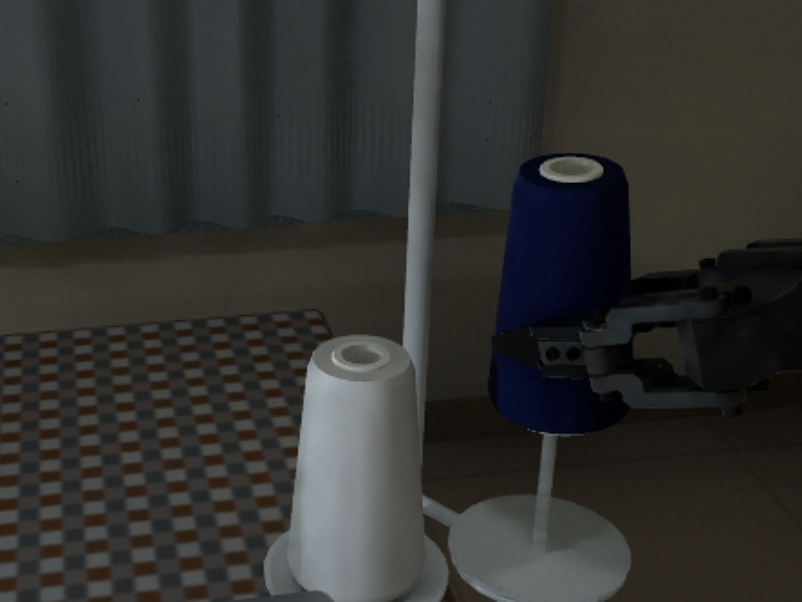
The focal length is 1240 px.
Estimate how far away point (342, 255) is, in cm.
215.3
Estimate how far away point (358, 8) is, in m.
1.92
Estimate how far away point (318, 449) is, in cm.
50.3
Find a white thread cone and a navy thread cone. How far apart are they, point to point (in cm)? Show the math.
White thread cone: at (354, 507), depth ≈ 50.4 cm
Navy thread cone: at (587, 235), depth ≈ 46.9 cm
Offset in the image plane ≈ 13.8 cm
Depth offset = 50.4 - 46.9 = 3.5 cm
Straight-line distance = sqrt(offset in the image plane^2 + depth offset^2) = sqrt(13.8^2 + 3.5^2) = 14.2 cm
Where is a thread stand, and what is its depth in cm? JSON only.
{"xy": [577, 572], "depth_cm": 55.0}
